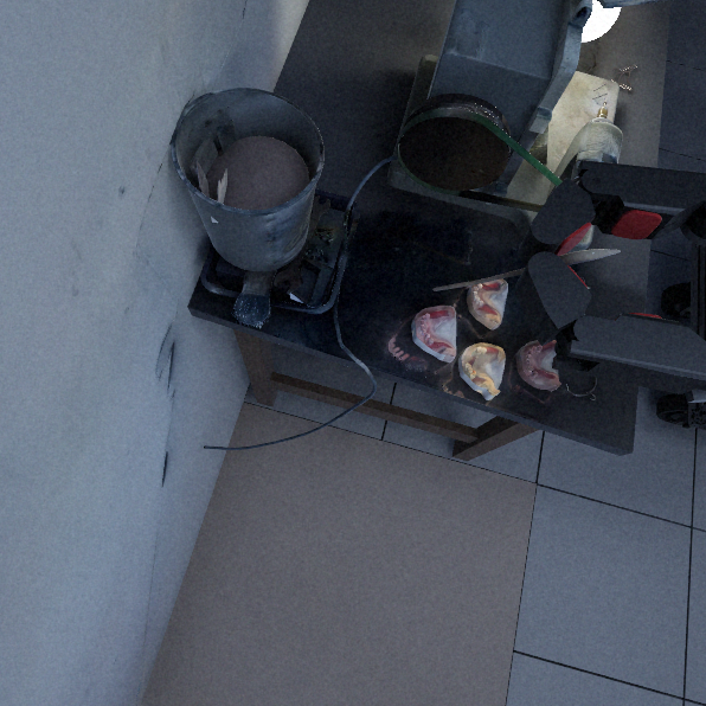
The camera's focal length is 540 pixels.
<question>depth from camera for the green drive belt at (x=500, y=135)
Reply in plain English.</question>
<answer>About 62.2cm from the camera.</answer>
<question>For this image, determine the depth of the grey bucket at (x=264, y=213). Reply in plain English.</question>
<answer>The depth is 54.7cm.</answer>
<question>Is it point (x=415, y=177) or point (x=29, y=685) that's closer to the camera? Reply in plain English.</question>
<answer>Point (x=29, y=685) is closer.</answer>
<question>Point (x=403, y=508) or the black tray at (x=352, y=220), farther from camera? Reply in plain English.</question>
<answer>I think point (x=403, y=508).</answer>
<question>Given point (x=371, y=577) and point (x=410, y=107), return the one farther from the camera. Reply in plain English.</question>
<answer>Point (x=371, y=577) is the more distant one.</answer>
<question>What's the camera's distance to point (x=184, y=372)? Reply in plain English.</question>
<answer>Close to 82.9cm.</answer>
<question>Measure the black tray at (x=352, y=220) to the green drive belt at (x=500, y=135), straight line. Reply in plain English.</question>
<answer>23.8cm</answer>
